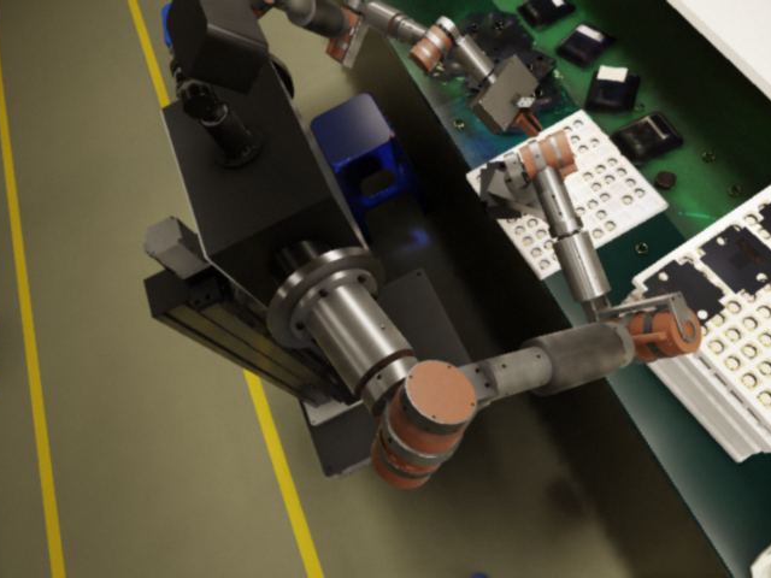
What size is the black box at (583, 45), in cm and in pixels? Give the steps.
Actual size: about 12.1 cm
Edges: (568, 61), (600, 28)
Size in pixels = sqrt((600 - 568)^2 + (61 - 28)^2) = 46 px
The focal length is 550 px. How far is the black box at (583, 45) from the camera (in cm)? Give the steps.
Distance = focal length * actual size / size in pixels = 550 * 12.1 / 46 = 144.7 cm
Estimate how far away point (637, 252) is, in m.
1.245
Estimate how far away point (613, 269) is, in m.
1.244
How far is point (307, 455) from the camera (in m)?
1.991
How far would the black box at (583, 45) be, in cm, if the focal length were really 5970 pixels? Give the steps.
Distance = focal length * actual size / size in pixels = 5970 * 12.1 / 46 = 1570.4 cm
